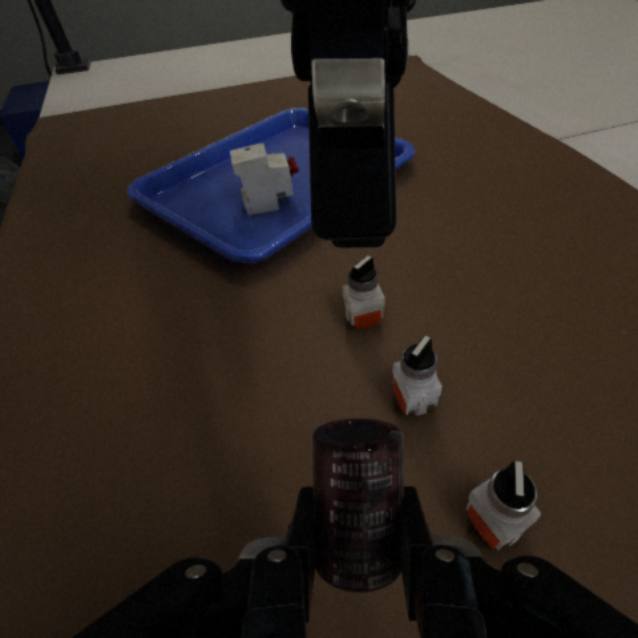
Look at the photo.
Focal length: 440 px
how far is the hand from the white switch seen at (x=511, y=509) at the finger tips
14.3 cm.

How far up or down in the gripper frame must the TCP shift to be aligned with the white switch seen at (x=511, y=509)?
5.1 cm down.

